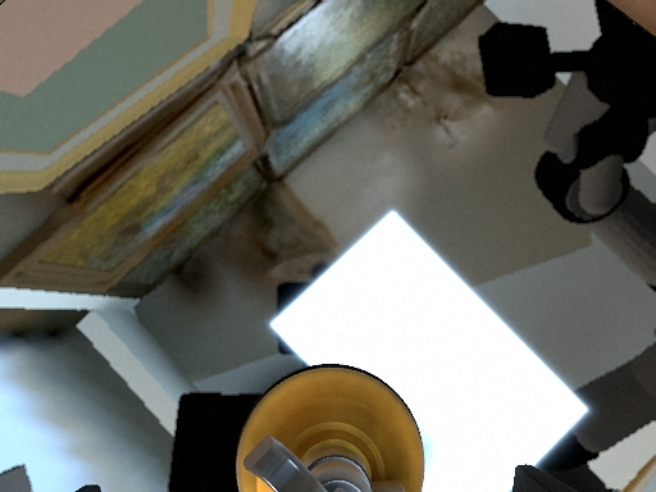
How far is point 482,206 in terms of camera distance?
15.3cm

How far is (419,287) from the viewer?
0.150 m

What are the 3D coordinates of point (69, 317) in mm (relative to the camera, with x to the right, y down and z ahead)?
(-73, 20, 145)

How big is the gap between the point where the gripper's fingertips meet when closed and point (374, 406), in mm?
31

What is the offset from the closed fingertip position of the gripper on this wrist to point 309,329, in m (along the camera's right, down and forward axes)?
(-0.002, -0.029, 0.040)

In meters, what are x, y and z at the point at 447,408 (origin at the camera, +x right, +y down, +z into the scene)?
(0.034, 0.046, 0.145)

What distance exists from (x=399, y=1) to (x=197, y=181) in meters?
0.084

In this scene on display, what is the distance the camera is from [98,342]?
5.69 inches

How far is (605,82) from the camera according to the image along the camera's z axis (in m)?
0.160

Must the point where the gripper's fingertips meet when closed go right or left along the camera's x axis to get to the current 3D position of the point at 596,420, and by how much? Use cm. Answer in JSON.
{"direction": "right", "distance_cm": 7.9}

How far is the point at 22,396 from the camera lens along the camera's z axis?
142mm

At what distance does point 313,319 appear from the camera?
0.483ft

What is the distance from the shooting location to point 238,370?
14.5 centimetres

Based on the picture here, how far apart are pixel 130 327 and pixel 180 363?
17 millimetres

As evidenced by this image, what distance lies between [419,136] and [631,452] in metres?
0.108

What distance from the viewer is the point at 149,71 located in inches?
6.12

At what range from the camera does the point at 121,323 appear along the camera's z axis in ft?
0.477

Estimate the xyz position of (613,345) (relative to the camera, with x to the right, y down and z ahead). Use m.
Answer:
(0.082, 0.029, 0.149)

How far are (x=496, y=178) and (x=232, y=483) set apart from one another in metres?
0.115

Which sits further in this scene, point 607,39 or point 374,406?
point 607,39

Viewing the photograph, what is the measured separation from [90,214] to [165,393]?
56 mm

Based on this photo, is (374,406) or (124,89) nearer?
(374,406)

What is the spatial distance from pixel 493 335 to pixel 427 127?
64mm

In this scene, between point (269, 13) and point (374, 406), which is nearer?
point (374, 406)
